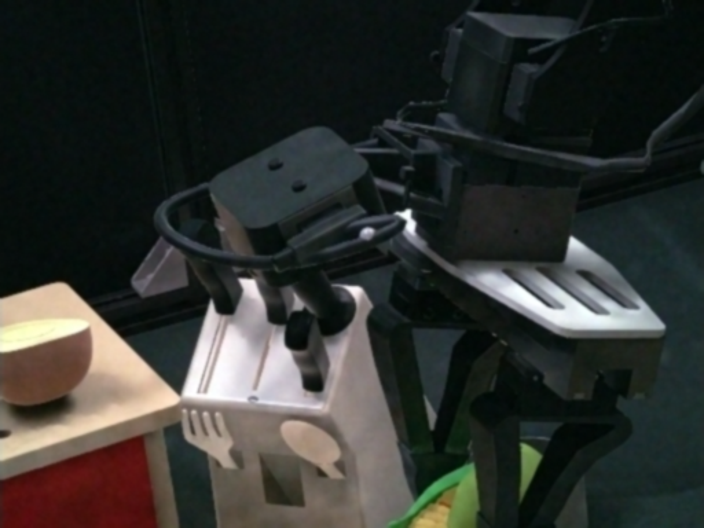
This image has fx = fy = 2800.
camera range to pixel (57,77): 1455 millimetres
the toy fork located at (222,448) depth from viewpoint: 1215 millimetres
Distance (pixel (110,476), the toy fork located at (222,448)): 52 millimetres
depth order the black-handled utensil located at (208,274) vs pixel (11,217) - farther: pixel (11,217)
